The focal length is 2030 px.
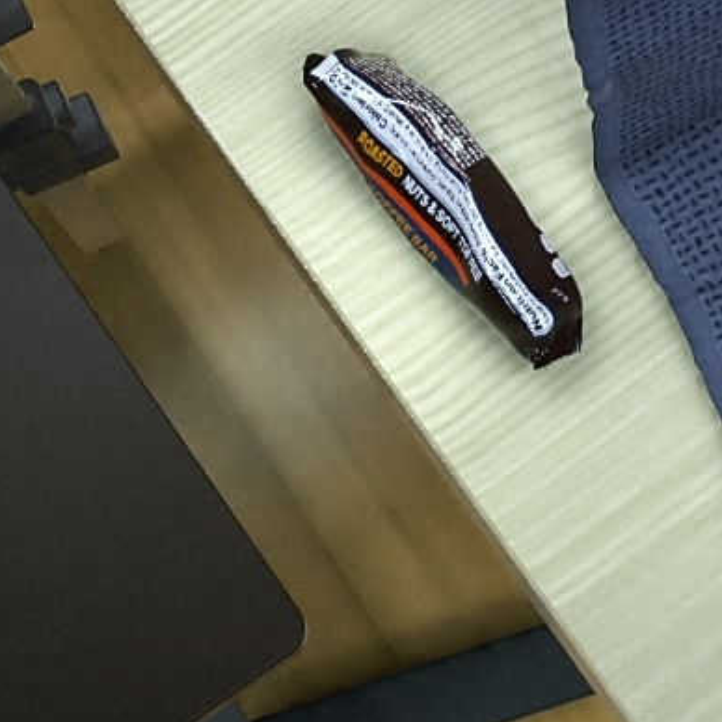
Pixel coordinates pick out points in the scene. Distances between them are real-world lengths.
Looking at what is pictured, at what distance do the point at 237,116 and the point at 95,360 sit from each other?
0.460ft

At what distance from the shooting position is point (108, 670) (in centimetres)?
54.1

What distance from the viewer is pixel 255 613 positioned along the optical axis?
0.543 meters

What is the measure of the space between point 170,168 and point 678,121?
2.629ft

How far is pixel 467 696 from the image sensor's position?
1.285 meters

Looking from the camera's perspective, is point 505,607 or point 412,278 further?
point 505,607

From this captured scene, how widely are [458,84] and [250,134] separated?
0.071 metres

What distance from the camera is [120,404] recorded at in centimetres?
55.9

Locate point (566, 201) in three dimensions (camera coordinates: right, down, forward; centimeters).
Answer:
(6.7, -5.1, 65.9)

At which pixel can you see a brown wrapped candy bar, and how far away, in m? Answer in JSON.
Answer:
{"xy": [393, 136], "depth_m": 0.639}

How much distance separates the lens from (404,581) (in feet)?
4.394

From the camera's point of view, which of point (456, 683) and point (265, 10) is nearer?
point (265, 10)

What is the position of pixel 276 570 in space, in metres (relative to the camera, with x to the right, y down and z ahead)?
(-0.056, 0.139, 1.346)

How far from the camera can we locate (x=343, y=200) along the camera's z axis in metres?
0.663

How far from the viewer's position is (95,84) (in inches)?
56.46

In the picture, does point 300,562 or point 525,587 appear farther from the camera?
point 300,562

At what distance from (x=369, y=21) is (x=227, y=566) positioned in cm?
21.7

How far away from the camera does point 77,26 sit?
144.5cm
